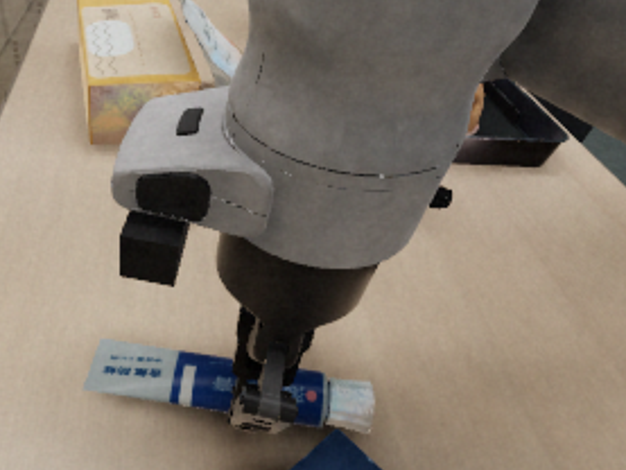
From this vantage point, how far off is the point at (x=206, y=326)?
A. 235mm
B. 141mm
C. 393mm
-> C
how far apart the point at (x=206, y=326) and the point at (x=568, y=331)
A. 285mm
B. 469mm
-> A
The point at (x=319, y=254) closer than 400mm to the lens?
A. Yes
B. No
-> A
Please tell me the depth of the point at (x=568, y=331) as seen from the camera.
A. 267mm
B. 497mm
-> B
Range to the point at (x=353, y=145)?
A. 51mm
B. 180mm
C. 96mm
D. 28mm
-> B
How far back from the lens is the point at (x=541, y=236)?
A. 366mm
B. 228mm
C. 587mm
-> C
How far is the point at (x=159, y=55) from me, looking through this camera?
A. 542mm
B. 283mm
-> A
